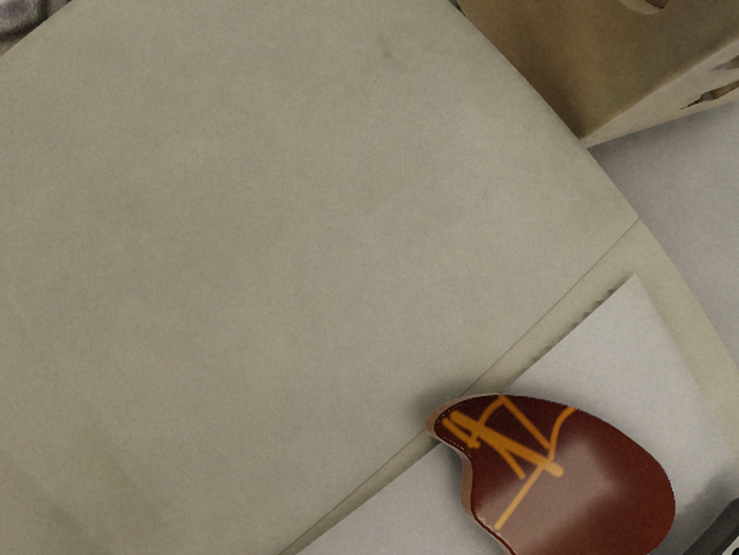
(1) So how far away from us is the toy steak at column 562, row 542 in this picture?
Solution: It's 176 mm away.
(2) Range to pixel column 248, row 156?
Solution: Roughly 188 mm.
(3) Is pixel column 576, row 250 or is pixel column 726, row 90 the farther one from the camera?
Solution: Pixel column 726, row 90 is farther.
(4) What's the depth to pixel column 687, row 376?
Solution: It's roughly 206 mm from the lens.
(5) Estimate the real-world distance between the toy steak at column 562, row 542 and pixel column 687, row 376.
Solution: Around 77 mm.
